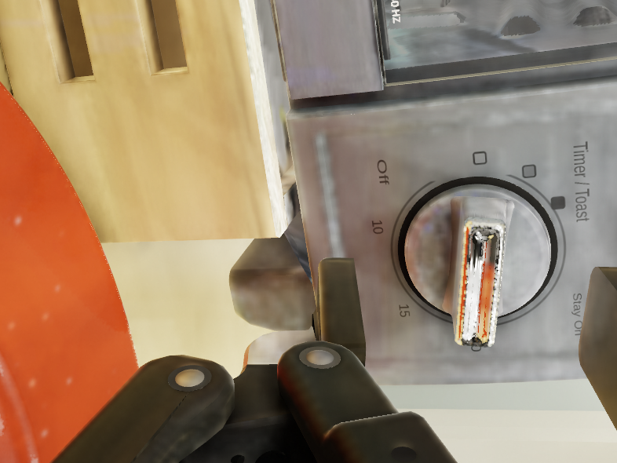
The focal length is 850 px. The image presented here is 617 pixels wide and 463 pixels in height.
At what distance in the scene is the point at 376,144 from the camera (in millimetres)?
204

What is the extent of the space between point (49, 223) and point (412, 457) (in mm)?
124

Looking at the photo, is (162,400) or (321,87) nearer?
(162,400)

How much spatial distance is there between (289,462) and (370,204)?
0.10m

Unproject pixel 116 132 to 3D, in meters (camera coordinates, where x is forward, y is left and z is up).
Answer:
(0.212, 0.048, 0.025)

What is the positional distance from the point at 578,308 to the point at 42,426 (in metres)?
0.13

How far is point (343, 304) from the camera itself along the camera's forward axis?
144 mm

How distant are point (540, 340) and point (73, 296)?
4.58 inches

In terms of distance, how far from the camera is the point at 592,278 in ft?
0.54

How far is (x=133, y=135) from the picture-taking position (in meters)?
0.21

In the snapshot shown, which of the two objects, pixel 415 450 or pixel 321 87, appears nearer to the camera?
pixel 415 450

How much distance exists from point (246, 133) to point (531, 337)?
8.8 cm

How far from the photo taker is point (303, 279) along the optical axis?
9.36 inches

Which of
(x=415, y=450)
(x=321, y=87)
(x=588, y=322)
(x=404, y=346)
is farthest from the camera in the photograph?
(x=404, y=346)

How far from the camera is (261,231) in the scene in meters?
0.21

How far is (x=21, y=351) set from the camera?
0.19 metres

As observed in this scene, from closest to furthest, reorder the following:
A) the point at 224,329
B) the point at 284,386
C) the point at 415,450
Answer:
1. the point at 415,450
2. the point at 284,386
3. the point at 224,329

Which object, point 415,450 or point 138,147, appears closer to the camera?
point 415,450

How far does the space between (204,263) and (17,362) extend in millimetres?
143

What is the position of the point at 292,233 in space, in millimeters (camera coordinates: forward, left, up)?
(256, 5, -1)

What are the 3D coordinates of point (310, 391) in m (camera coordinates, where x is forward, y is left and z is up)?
(0.114, 0.000, -0.021)

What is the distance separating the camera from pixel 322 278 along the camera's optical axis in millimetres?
155

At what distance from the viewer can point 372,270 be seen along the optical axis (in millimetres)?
217
